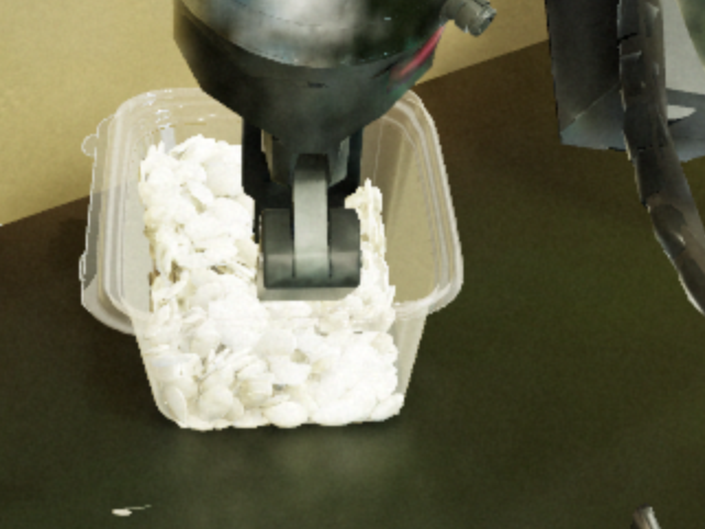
Work out how far the surface at 618,400 is from the camera's viewpoint.
81.8 centimeters.
depth from camera for the surface at 185,205
85.6 centimeters or so.
Range to the surface at 42,29?
Close to 89.5 centimeters.
What's the z-distance of the surface at 308,185 from the camera?
The camera is 57.1 centimeters from the surface at 308,185.
please estimate depth for the surface at 236,51
Estimated at 51.8 centimeters.
Is the surface at 519,38 nearer to the point the photo was taken from than the surface at 23,433?
no
